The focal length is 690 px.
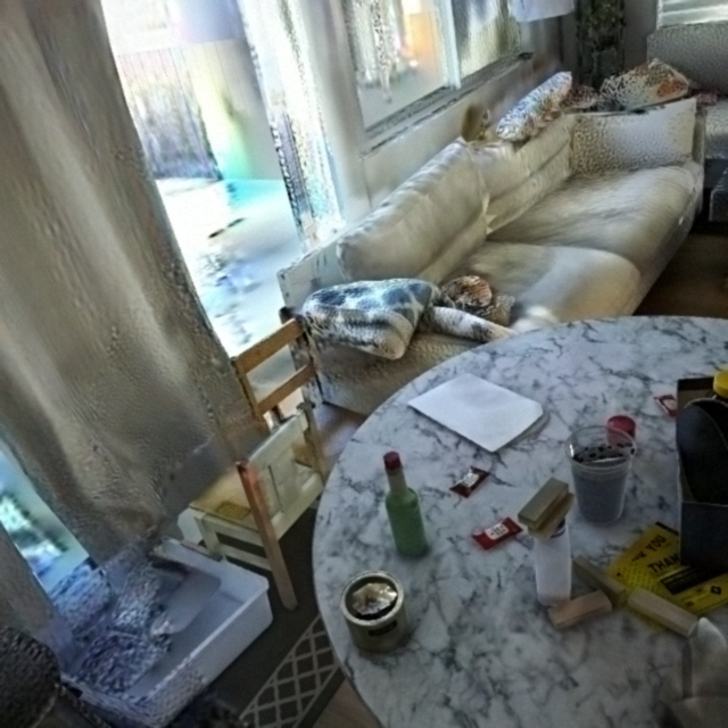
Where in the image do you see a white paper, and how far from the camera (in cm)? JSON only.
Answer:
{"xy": [453, 402], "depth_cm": 129.5}

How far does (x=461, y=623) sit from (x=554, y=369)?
1.970 feet

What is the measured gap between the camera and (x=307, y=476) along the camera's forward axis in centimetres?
193.5

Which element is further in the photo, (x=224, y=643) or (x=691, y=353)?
(x=224, y=643)

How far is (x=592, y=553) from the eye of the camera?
0.955 m

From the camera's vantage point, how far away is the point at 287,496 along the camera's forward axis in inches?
71.03

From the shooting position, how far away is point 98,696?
170.7 centimetres

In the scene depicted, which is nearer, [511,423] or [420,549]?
[420,549]

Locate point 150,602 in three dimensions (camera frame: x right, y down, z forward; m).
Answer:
(-0.589, 0.658, 1.897)

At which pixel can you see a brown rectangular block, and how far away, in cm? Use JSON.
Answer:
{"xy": [552, 487], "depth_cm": 84.8}

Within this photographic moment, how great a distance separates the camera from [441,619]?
0.912 meters

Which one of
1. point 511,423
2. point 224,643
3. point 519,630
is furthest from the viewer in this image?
point 224,643

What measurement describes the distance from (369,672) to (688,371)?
2.607ft

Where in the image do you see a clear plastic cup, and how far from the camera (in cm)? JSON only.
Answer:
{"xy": [600, 506], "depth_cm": 97.0}

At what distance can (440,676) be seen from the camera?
844mm

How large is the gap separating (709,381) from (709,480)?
0.202 meters

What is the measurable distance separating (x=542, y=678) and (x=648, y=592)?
0.581 feet

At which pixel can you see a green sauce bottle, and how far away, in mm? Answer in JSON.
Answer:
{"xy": [398, 514], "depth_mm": 964}

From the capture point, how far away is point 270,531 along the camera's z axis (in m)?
1.757

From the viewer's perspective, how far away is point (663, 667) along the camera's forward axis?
800mm

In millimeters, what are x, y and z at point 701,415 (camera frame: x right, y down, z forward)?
(442, 68, 901)
